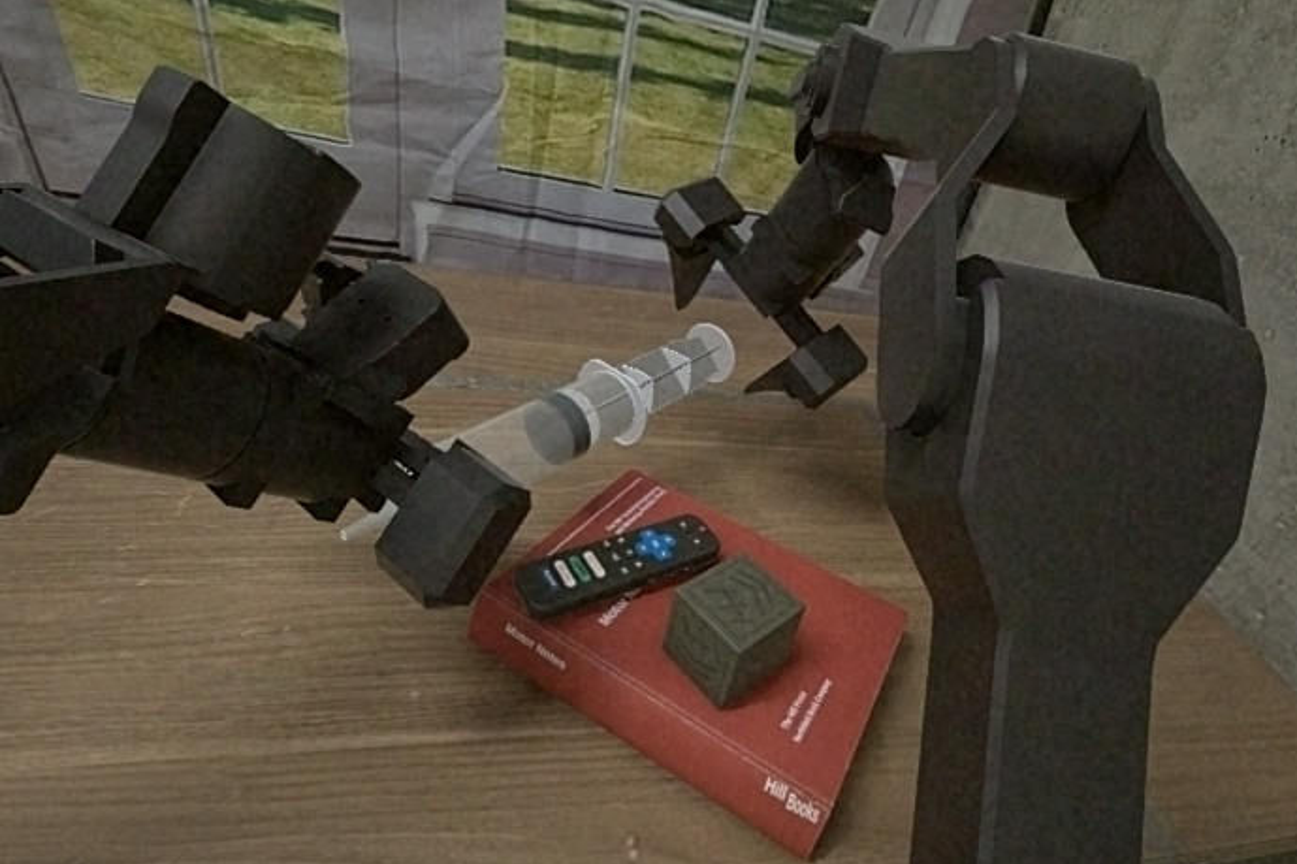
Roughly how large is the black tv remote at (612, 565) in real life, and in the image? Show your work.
Real span: about 13.5 cm
Edges: (519, 597), (714, 532)
Apparent span = sqrt((714 - 519)^2 + (597 - 532)^2) = 206 px
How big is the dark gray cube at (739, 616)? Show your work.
Real span: about 7.4 cm
Edges: (681, 670), (777, 581)
Apparent span = sqrt((777 - 681)^2 + (670 - 581)^2) = 131 px
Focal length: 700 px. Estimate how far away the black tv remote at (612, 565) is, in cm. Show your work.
Distance from the camera = focal length * real span / apparent span = 700 * 13.5 / 206 = 45.9 cm
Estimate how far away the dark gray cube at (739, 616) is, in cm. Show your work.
Distance from the camera = focal length * real span / apparent span = 700 * 7.4 / 131 = 39.5 cm
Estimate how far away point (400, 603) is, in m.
0.444
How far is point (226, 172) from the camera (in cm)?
22.4
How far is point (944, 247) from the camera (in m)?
0.164
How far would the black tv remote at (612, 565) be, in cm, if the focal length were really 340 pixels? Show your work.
Distance from the camera = focal length * real span / apparent span = 340 * 13.5 / 206 = 22.3 cm
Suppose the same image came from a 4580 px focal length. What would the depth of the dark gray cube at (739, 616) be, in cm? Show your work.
Distance from the camera = focal length * real span / apparent span = 4580 * 7.4 / 131 = 258.7 cm
